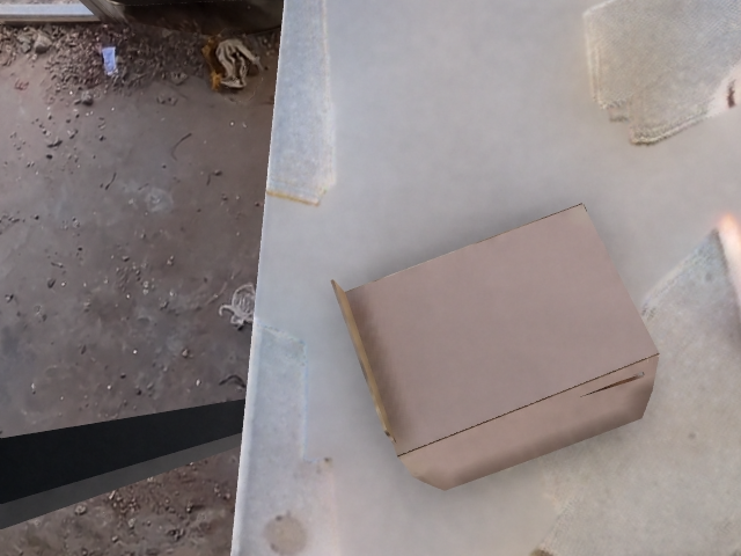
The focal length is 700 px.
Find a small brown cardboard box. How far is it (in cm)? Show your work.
Location: (555, 306)
Edge pixels: (369, 392), (631, 298)
Size in pixels = sqrt((631 - 369)**2 + (392 - 298)**2) = 278 px
Physical size ~ 9.3 cm
Distance = focal length * physical size / size in pixels = 700 * 9.3 / 278 = 23.4 cm
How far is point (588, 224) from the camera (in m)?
0.239
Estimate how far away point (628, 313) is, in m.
0.228
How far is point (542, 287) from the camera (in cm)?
23.7
